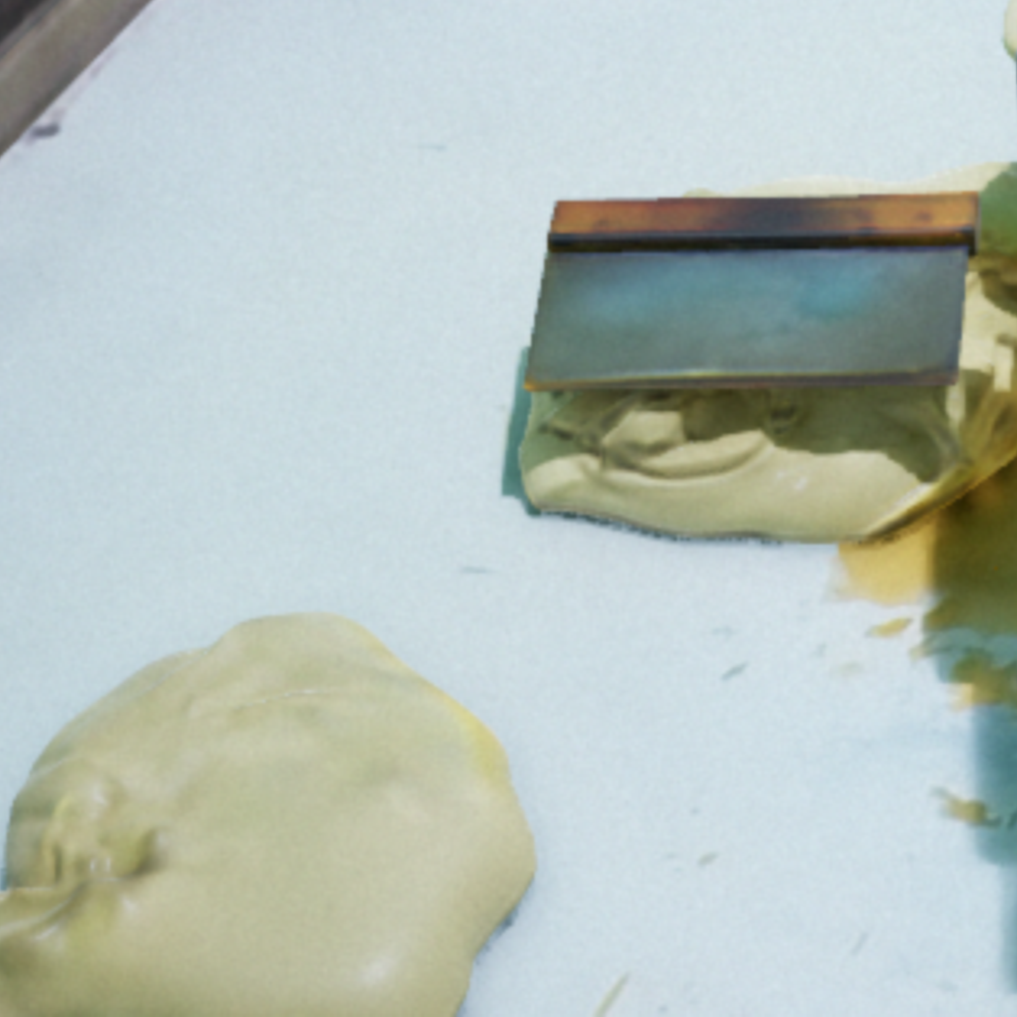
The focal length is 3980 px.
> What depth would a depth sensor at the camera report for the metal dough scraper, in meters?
Roughly 1.84 m from the viewpoint.
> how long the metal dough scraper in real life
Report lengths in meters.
My estimate is 0.20 m.
